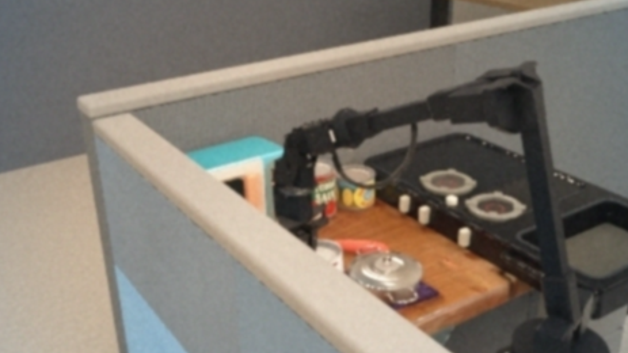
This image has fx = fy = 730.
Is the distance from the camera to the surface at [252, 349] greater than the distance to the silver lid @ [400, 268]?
no
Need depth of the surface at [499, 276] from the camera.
about 105.4cm
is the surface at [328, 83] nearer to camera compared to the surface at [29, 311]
yes
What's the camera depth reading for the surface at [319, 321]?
about 60.5cm
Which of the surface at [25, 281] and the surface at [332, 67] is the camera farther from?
the surface at [25, 281]
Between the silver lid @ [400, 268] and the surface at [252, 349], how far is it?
about 31.2cm
